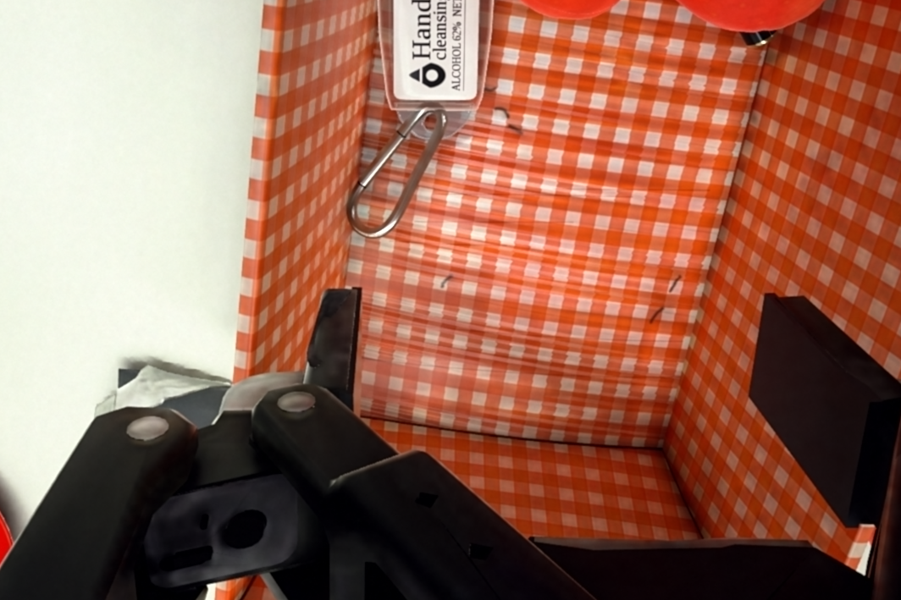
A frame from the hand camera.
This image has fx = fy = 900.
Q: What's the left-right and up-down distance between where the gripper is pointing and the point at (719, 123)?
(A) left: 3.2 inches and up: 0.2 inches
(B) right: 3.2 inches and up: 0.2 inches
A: B
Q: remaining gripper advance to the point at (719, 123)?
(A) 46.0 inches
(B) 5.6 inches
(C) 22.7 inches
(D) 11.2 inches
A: B
